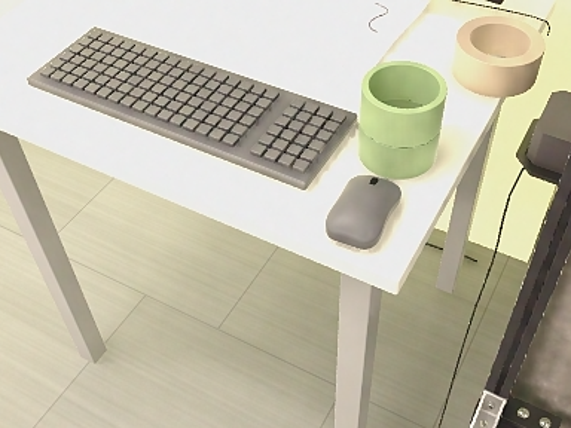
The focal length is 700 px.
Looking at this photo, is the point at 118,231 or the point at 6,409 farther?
the point at 118,231

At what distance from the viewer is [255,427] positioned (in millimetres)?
1388

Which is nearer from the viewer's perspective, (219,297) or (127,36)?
(127,36)

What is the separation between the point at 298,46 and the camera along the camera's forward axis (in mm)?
989

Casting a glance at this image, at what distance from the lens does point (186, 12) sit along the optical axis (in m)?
1.059

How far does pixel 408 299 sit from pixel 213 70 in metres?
0.843

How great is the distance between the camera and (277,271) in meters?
1.646

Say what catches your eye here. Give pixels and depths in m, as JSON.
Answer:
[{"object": "keyboard", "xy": [292, 122], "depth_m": 0.850}, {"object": "computer mouse", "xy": [376, 204], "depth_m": 0.738}]

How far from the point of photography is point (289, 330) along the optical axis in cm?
153.5

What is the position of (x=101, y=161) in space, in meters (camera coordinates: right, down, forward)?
(-0.220, -0.063, 0.851)

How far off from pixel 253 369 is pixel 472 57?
2.781ft

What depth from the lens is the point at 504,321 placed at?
5.019 ft

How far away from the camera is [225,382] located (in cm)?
145.6

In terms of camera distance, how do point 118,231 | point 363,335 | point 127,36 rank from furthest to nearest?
point 118,231 > point 127,36 > point 363,335

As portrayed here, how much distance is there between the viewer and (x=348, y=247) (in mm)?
744

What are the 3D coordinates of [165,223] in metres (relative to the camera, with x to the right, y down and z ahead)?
(-0.297, 0.024, 1.757)

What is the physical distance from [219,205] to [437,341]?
86.6 cm

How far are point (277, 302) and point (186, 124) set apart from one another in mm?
801
